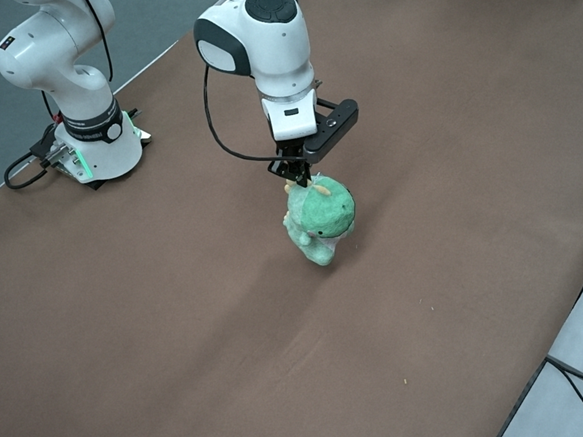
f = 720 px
Question: The green dinosaur plush at [316, 221] and pixel [235, 225]: which of them is farther from the lens?
Answer: pixel [235, 225]

Question: Pixel [447, 119] and pixel [332, 342]: which of them is farther from the lens?
Answer: pixel [447, 119]

Question: Pixel [301, 420] and pixel [533, 203]: which of them is farther from the lens?
Answer: pixel [533, 203]

Question: Checking: how far is pixel [57, 26] from my camera right now? (in feet) No need to be exact. Just the number.
Answer: 4

Question: How far off is pixel [97, 283] from whoever took this picture? (in feet) No need to be exact. Just the number.
Answer: 5

